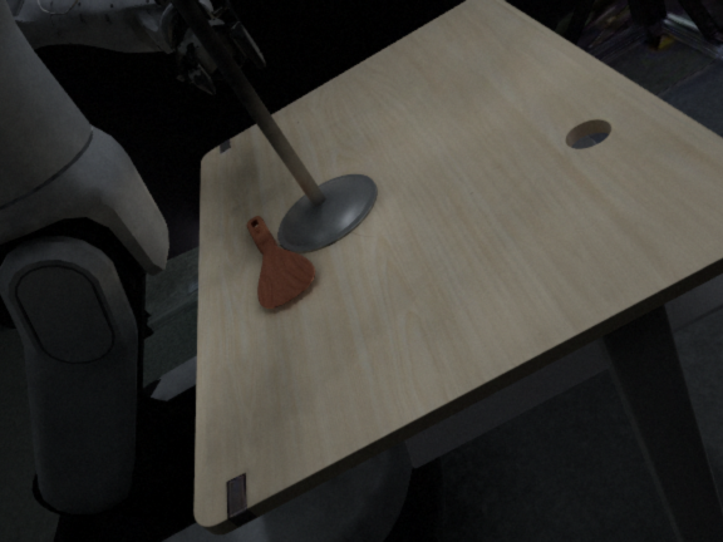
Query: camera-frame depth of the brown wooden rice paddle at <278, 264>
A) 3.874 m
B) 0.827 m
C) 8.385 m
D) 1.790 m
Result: B)
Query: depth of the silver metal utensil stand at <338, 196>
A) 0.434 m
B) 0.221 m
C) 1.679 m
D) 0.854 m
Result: D)
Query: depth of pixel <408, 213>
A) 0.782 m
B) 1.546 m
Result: A)
